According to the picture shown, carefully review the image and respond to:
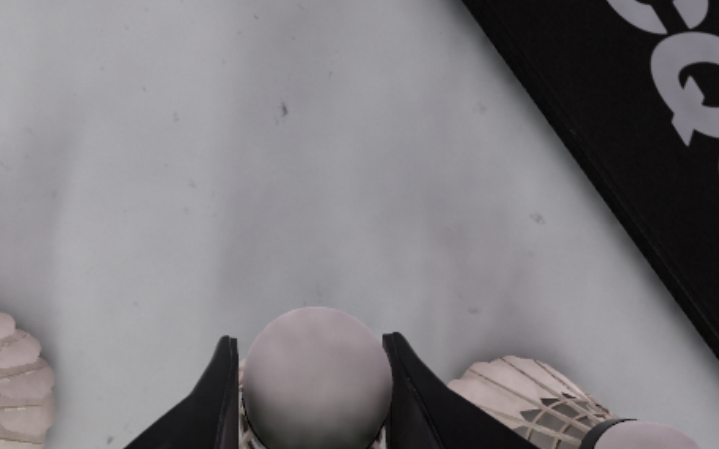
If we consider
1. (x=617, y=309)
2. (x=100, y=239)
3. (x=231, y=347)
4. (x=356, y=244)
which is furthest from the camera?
(x=617, y=309)

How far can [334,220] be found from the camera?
0.264 meters

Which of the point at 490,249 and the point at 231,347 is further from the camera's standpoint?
the point at 490,249

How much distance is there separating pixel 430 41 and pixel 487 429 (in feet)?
0.683

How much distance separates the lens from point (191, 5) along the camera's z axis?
0.268 m

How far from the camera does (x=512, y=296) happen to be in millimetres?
275

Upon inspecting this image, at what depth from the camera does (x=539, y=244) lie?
282mm

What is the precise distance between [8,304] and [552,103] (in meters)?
0.205

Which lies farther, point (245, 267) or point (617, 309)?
point (617, 309)

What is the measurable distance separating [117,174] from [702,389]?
22.2 centimetres

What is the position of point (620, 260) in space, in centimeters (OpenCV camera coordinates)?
(9.5, 1.3, 28.9)

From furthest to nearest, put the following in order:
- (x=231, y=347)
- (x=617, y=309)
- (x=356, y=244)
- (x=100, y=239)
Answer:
(x=617, y=309), (x=356, y=244), (x=100, y=239), (x=231, y=347)

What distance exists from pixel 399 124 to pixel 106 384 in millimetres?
139

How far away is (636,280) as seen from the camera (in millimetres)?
289

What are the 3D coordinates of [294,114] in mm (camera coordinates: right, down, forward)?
(-24, -40, 269)

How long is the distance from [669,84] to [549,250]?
86mm

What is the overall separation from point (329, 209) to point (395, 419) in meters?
0.139

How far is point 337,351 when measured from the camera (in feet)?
0.390

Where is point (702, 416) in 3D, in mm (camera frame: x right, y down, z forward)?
(120, 68, 283)

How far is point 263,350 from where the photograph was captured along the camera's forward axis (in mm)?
122

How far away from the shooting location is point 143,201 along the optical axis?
9.73 inches

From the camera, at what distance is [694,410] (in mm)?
283

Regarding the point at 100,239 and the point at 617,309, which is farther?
the point at 617,309
